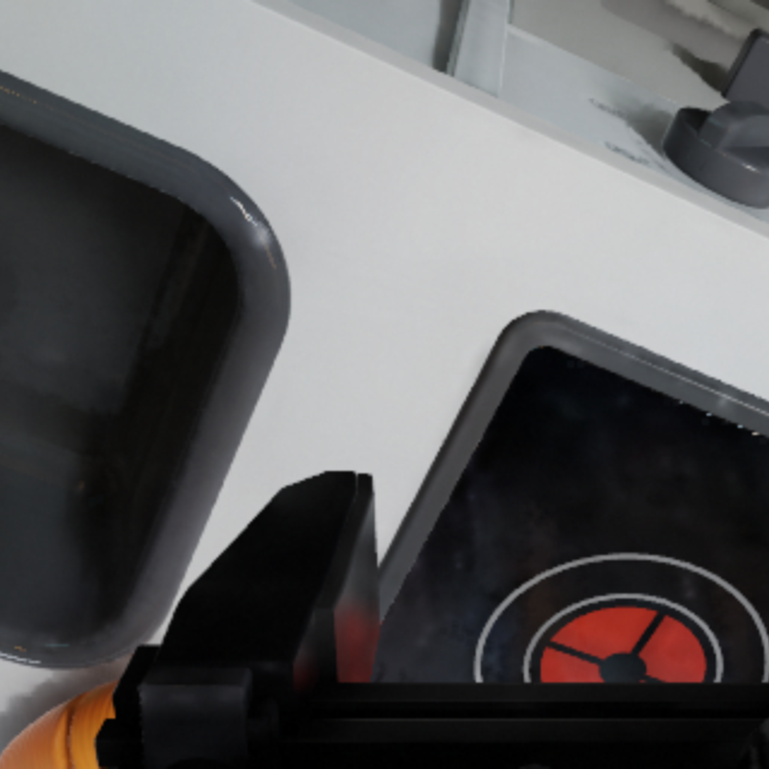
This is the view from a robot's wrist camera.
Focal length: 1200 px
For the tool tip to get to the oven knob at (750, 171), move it 56 millimetres to the right, 11 millimetres up and 191 millimetres forward.
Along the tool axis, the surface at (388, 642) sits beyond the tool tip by 163 millimetres.
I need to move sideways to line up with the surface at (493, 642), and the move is 17 millimetres to the left.
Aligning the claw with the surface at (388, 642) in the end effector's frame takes 49 millimetres to the left and 127 millimetres down.
